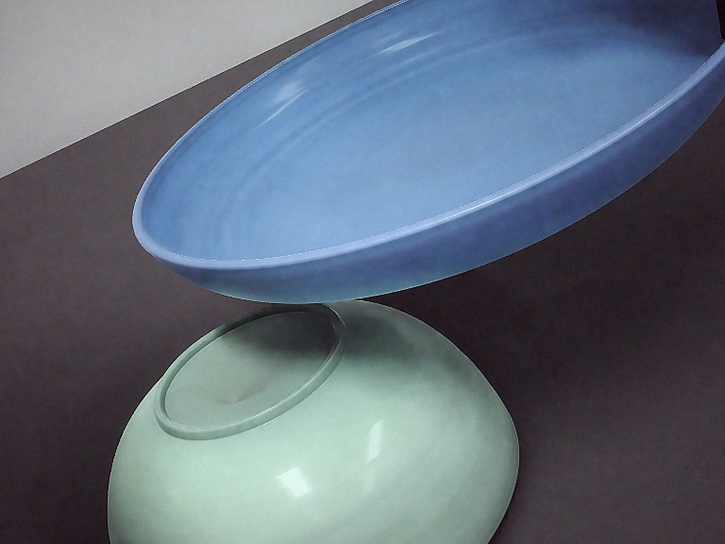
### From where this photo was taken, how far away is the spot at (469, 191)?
It's about 0.282 metres away.

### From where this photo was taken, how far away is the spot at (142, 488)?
It's about 0.280 metres away.

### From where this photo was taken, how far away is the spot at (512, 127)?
It's about 0.308 metres away.

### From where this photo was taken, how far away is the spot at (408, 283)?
It's about 0.239 metres away.

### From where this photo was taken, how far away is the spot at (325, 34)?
It's about 0.856 metres away.

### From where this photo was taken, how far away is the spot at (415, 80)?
It's about 0.380 metres away.

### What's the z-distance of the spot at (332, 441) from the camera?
Roughly 0.264 metres from the viewpoint.

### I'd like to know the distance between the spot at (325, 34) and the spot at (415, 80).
~0.497 metres

